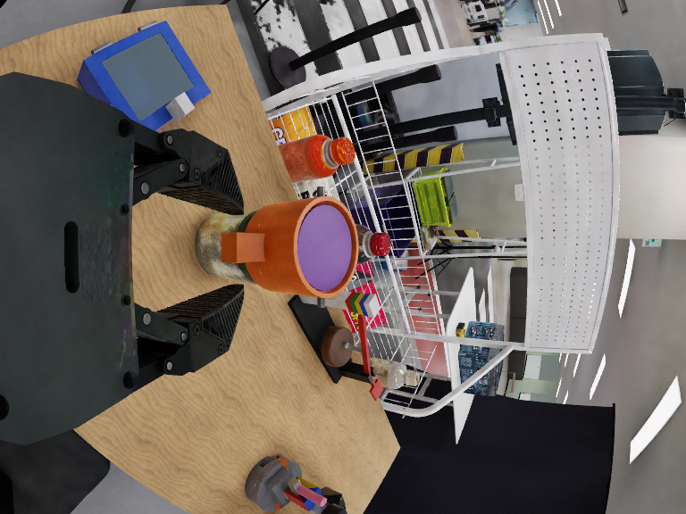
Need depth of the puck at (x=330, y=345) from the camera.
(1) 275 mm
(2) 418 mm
2
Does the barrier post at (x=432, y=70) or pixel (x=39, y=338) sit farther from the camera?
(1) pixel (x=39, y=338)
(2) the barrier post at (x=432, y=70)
2
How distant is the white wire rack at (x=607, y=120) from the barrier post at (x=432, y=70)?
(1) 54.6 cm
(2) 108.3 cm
2
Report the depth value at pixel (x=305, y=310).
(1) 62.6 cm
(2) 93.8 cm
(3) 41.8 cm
3
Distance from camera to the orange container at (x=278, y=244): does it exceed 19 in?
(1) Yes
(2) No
2
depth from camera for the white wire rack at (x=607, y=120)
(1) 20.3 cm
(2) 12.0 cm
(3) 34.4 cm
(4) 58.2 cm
3
